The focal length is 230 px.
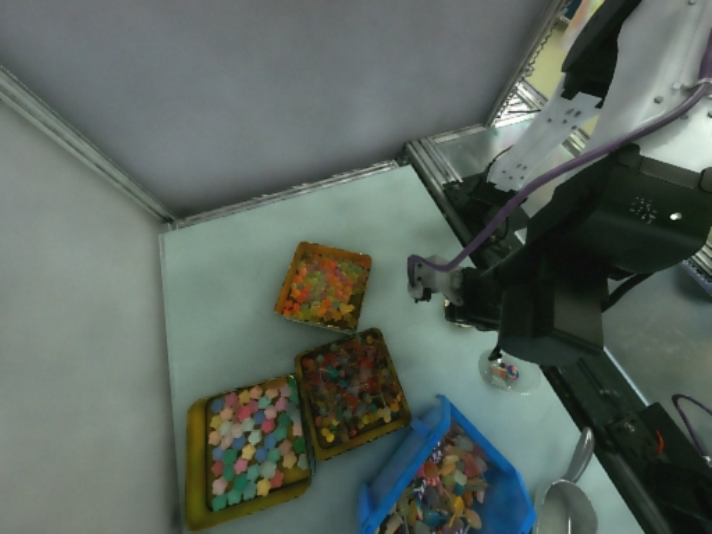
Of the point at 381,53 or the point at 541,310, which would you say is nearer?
the point at 541,310

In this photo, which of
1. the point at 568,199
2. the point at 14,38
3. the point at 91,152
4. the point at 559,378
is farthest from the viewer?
the point at 559,378

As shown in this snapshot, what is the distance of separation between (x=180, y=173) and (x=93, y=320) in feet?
1.162

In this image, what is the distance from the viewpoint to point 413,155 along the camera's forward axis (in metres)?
0.705

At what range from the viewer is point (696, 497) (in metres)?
0.344

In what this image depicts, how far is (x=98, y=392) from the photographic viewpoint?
1.055 ft

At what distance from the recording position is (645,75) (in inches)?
6.84

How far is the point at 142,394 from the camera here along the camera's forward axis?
1.270ft

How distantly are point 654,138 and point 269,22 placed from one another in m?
0.520

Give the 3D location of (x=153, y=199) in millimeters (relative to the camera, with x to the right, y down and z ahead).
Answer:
(-503, -168, 565)

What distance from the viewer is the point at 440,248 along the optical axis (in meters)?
0.580

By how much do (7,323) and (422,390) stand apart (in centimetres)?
58.6

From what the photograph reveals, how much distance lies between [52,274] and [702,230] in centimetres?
66.9

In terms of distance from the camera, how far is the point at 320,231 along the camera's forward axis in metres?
0.585

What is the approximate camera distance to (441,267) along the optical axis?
0.215m

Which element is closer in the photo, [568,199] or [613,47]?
[568,199]

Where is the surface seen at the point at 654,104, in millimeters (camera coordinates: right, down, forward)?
(212, -115, 162)

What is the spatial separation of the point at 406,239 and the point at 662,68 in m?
0.436

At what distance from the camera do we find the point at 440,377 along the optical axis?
1.509 ft

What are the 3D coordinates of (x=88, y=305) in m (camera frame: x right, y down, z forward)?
(-0.412, 0.059, 0.350)

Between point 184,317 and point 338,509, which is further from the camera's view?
point 184,317

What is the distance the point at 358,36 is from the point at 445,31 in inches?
8.08

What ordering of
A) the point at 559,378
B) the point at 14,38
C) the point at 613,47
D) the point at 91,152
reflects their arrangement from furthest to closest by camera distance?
1. the point at 559,378
2. the point at 91,152
3. the point at 14,38
4. the point at 613,47
